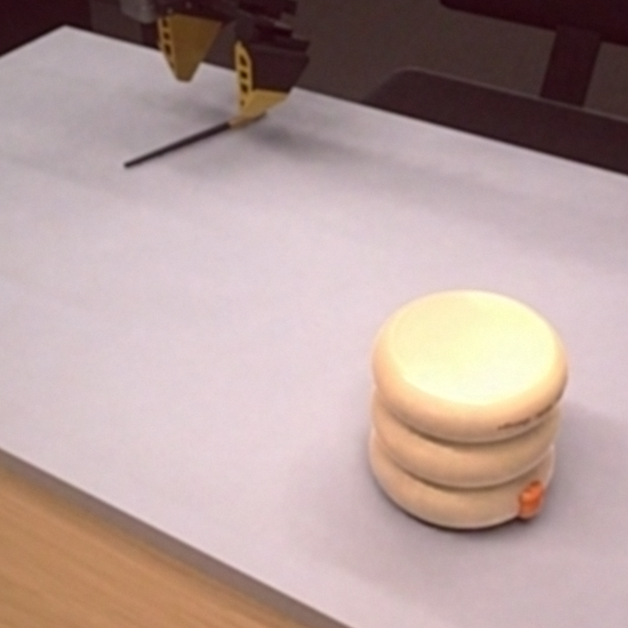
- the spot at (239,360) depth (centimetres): 68
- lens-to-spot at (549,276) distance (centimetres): 75
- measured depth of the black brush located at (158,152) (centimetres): 90
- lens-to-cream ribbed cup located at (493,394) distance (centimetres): 50
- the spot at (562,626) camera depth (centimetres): 51
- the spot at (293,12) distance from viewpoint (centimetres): 85
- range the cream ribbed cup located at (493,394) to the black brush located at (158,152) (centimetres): 49
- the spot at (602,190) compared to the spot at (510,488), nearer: spot at (510,488)
